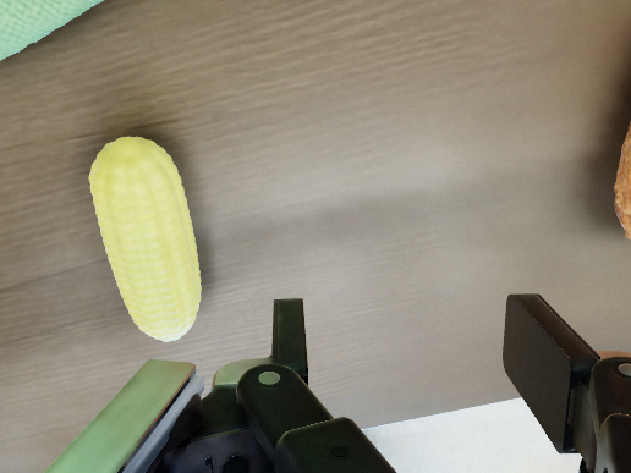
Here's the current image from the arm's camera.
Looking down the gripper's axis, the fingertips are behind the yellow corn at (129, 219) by 5.2 centimeters.
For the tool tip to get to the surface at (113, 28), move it 8.5 centimeters left, 7.4 centimeters up and 6.2 centimeters forward.
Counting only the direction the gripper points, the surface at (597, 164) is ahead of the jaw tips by 10.1 centimeters.
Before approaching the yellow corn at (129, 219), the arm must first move 8.2 centimeters left and 1.3 centimeters up.
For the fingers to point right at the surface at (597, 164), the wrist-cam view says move up.
